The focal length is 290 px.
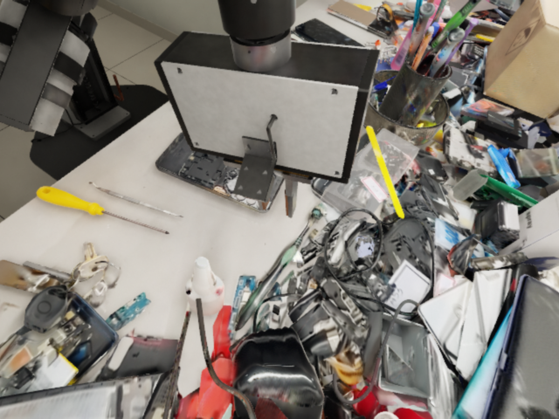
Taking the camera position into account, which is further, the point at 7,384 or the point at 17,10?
the point at 17,10

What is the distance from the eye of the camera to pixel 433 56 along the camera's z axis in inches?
17.22

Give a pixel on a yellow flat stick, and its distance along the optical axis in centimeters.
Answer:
(385, 174), 41.0 centimeters

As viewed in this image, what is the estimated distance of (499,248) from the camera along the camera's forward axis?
394mm

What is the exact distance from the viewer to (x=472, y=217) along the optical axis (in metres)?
0.434

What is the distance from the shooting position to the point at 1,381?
0.787 feet

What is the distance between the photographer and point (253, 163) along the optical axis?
0.234m

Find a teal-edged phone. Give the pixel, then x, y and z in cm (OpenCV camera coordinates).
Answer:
(466, 407), at (16.0, 16.9, 25.9)

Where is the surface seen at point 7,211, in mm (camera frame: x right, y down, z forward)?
(-1097, 8, 1137)

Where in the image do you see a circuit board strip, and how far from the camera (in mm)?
[133, 309], 299 mm

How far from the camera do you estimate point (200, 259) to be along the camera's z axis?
0.734 feet

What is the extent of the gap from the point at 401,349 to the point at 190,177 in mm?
326

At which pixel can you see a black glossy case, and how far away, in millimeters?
(295, 379), 253 millimeters

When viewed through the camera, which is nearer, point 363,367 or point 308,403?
point 308,403

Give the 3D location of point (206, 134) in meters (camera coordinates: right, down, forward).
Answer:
(-0.060, -0.061, 0.237)

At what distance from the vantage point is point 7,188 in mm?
1190

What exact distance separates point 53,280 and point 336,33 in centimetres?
68.3

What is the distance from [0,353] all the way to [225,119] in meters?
0.283

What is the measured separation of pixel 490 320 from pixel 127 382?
36.1 cm

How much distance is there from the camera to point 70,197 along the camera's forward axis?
13.40 inches
